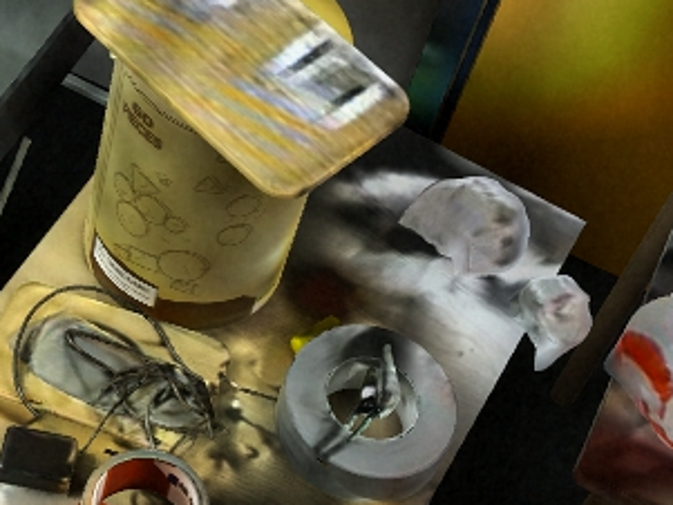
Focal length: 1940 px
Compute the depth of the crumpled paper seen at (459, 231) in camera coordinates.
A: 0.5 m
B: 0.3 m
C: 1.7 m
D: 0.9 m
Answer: C
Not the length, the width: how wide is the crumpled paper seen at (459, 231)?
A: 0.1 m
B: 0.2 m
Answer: A
